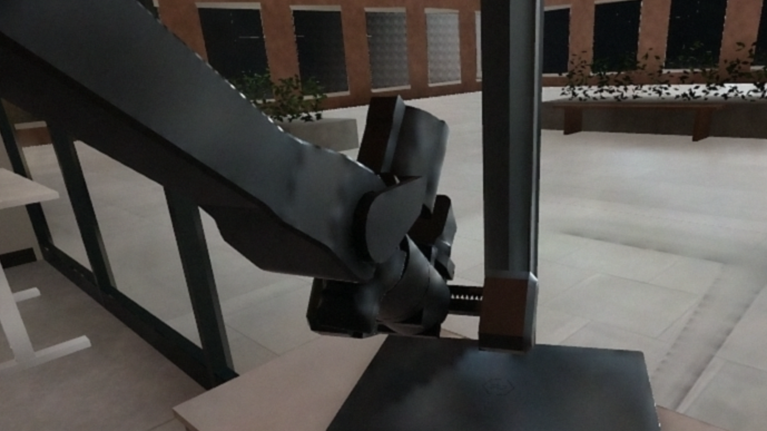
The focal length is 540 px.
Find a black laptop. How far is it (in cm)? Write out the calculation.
Pixel: (577, 420)
Opposite edges: (359, 379), (657, 417)
Size in the image = sqrt((657 - 359)^2 + (417 - 379)^2) = 300 px
Physical size: about 37.1 cm
Depth = focal length * physical size / size in the image = 540 * 37.1 / 300 = 66.8 cm
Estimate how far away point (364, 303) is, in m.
0.304
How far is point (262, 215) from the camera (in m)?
0.222
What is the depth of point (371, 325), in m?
0.307
